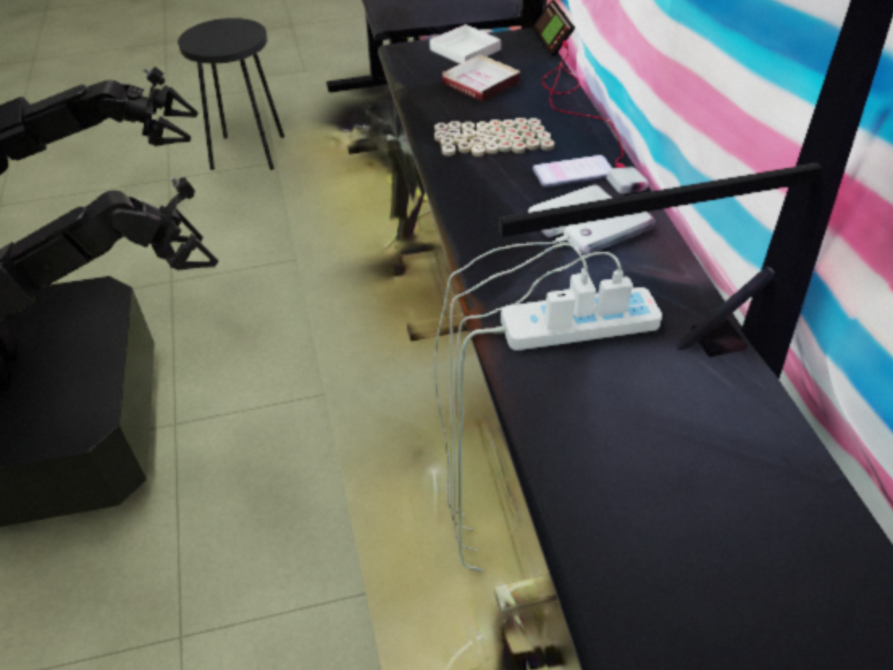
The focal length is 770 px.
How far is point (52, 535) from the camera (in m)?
1.81
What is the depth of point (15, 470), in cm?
165.0
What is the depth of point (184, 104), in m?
1.76
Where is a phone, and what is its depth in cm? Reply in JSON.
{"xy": [549, 178], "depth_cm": 142.6}
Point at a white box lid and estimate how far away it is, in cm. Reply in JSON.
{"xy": [454, 41], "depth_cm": 185.0}
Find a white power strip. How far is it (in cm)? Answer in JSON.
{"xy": [524, 331], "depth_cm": 112.7}
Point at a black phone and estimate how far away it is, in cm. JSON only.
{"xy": [557, 25], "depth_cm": 178.8}
